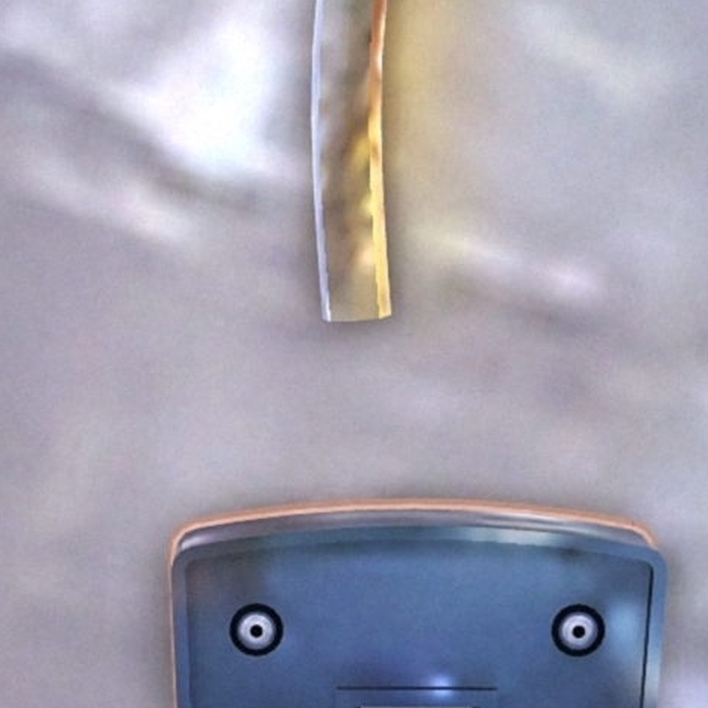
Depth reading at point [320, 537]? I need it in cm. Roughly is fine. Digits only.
21

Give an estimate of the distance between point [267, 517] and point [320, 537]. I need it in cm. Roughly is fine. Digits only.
1

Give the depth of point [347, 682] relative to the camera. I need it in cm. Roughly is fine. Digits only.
22

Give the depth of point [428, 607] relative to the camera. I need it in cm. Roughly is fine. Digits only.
22

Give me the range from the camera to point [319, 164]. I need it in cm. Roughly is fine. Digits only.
21

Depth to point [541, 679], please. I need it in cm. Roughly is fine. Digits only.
22

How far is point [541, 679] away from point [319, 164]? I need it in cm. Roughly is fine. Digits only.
7

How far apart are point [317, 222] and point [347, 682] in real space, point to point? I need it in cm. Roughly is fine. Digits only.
5

